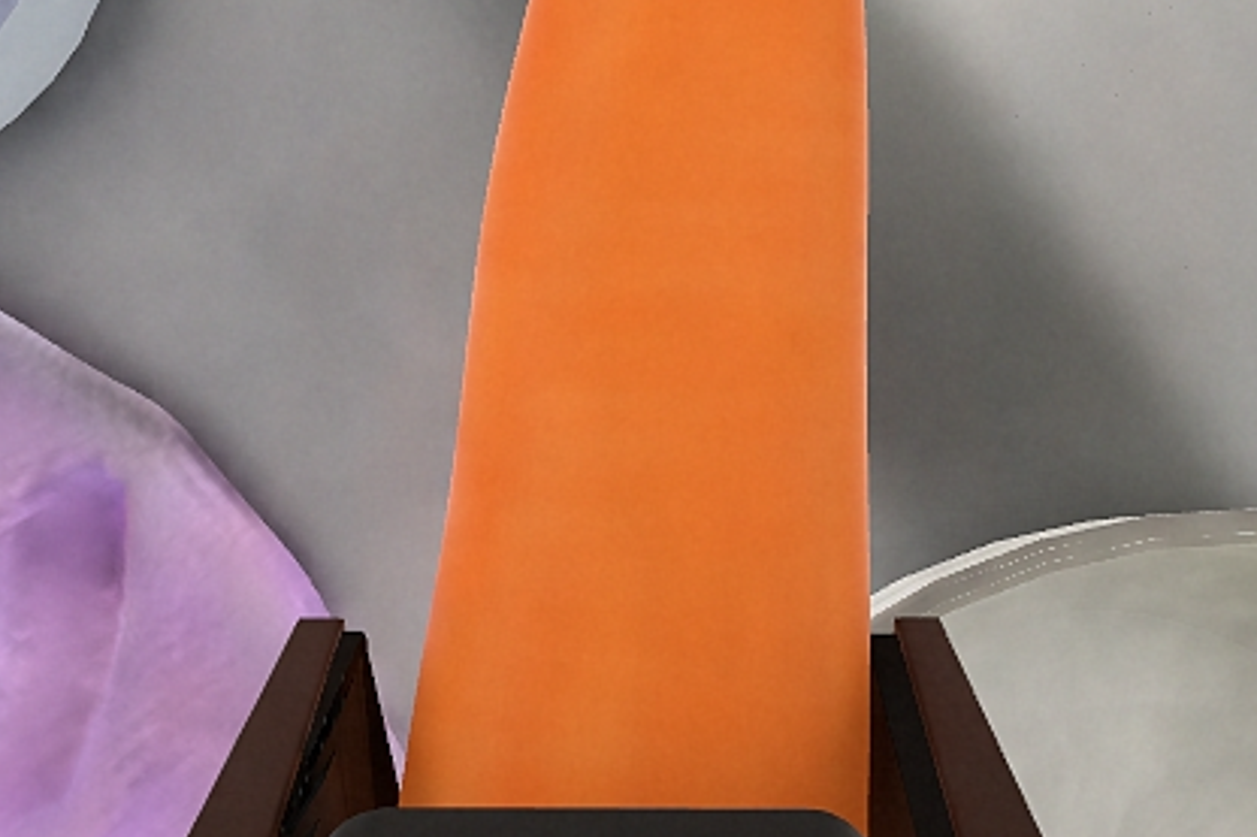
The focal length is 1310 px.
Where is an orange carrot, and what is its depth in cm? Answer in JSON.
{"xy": [681, 560], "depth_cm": 10.7}
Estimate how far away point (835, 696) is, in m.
0.112
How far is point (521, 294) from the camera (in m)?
0.113
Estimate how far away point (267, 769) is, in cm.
10.6
